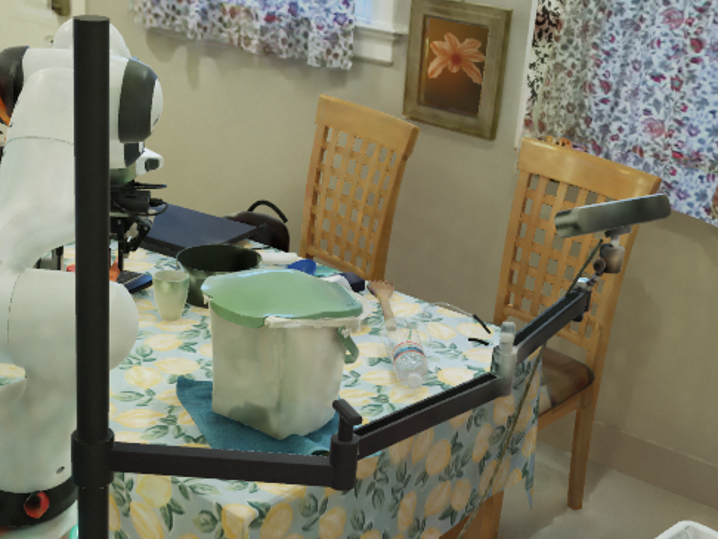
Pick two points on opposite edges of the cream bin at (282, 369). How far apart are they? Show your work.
Actual size ~ 25.1 cm
Edges: (212, 358), (357, 346)
Size in pixels = sqrt((357 - 212)**2 + (358 - 346)**2) = 145 px
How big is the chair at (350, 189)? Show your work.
Actual size ~ 47.2 cm
Edges: (332, 265), (370, 109)
Size in pixels = sqrt((370 - 332)**2 + (265 - 109)**2) = 161 px
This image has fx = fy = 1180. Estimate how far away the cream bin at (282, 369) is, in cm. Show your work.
Distance = focal length * actual size / size in pixels = 1180 * 25.1 / 145 = 204.3 cm
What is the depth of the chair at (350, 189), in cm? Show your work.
Distance = focal length * actual size / size in pixels = 1180 * 47.2 / 161 = 345.9 cm
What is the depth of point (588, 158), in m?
3.060
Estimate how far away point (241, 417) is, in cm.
204.3
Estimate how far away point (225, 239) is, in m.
2.807
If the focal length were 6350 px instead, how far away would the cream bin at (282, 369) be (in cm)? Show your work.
Distance = focal length * actual size / size in pixels = 6350 * 25.1 / 145 = 1099.2 cm
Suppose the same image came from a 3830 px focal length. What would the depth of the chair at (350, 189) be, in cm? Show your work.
Distance = focal length * actual size / size in pixels = 3830 * 47.2 / 161 = 1122.8 cm
